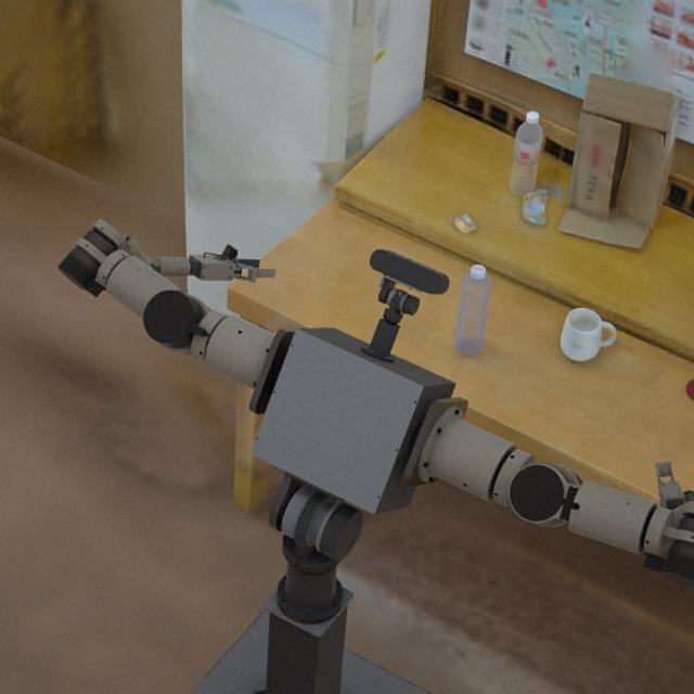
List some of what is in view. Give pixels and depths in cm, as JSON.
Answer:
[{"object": "white ceramic mug", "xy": [587, 332], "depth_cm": 447.4}, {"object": "clear plastic water bottle", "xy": [471, 317], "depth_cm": 447.0}, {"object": "cardboard box", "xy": [616, 202], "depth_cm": 488.9}]

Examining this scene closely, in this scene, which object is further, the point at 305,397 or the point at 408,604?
the point at 408,604

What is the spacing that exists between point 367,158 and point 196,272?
2.531ft

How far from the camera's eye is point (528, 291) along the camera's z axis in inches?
186.51

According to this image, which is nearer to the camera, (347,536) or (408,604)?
(347,536)

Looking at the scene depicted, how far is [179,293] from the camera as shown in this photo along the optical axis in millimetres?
3890

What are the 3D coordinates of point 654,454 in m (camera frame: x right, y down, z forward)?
(0.682, 0.239, 4.334)

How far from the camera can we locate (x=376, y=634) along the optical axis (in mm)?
4863

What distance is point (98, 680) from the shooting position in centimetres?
470.2

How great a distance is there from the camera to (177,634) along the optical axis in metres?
4.824

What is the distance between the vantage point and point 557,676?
4.799 meters

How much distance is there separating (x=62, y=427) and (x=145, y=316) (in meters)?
1.523

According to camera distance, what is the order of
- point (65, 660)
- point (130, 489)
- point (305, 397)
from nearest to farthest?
point (305, 397) → point (65, 660) → point (130, 489)

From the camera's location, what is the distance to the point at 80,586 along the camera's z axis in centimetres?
492.5

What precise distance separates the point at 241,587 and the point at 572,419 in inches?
41.32

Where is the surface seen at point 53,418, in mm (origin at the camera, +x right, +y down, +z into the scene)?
(-807, 196, 5380)

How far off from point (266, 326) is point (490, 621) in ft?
3.134

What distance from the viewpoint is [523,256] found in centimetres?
475.3
